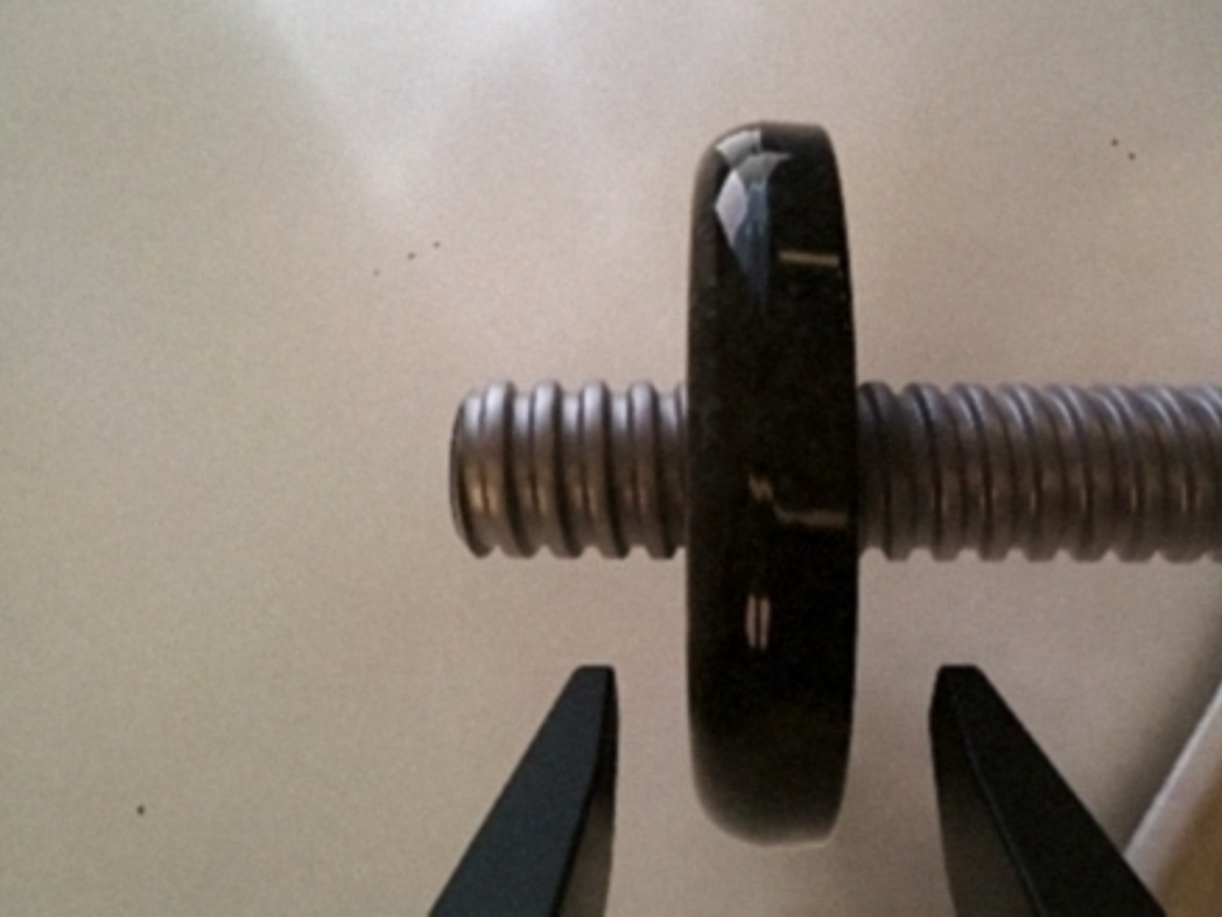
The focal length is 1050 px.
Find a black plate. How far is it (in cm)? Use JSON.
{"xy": [787, 661], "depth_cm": 9.9}
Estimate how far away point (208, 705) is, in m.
0.214
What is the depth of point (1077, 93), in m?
0.258
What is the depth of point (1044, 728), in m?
0.183
